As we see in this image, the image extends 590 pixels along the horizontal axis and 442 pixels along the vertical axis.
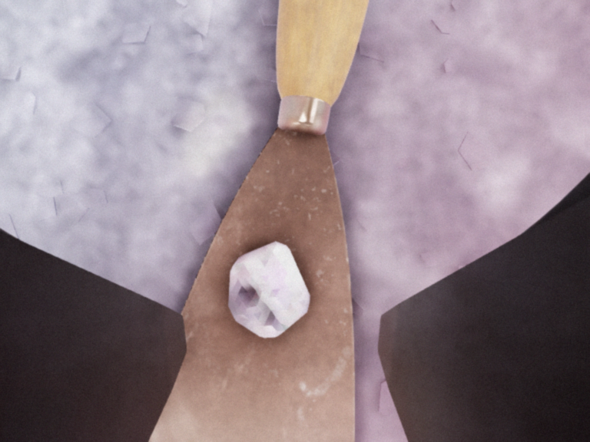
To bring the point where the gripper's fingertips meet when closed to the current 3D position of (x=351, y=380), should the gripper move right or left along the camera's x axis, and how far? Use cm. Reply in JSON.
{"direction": "right", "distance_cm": 2.2}

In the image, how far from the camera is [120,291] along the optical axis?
0.07 meters

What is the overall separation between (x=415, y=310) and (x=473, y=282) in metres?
0.02

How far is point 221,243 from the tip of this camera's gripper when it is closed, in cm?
3.8

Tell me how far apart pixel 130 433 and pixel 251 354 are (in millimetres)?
58

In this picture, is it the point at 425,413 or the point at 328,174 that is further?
the point at 328,174

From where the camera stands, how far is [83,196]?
0.14 metres

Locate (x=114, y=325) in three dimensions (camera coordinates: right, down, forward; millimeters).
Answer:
(-30, 18, 67)

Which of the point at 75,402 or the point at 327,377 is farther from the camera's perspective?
the point at 327,377

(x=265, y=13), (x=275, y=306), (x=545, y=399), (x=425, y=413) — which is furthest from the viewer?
(x=265, y=13)

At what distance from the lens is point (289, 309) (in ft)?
0.38

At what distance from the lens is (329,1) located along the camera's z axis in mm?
119

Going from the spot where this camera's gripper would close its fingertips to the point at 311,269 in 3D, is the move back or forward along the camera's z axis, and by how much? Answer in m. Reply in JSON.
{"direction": "forward", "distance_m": 0.023}

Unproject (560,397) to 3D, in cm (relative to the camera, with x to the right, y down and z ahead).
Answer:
(2.5, 1.7, 3.8)

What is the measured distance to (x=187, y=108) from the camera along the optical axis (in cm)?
13.6

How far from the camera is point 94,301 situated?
0.200 feet

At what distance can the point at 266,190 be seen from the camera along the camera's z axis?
12.9cm

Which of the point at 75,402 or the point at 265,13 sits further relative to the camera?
the point at 265,13

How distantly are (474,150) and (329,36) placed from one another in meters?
0.06

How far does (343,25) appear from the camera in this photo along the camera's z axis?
0.12m

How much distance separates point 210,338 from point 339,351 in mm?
42

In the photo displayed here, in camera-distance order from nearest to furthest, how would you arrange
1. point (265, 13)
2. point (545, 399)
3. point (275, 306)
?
point (545, 399)
point (275, 306)
point (265, 13)

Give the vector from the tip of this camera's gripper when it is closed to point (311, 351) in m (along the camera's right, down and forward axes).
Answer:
(0.009, 0.013, 0.023)

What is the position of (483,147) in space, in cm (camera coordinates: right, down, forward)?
(6.6, -2.6, 14.0)

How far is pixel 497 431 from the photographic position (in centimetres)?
4.9

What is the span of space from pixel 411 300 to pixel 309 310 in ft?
0.18
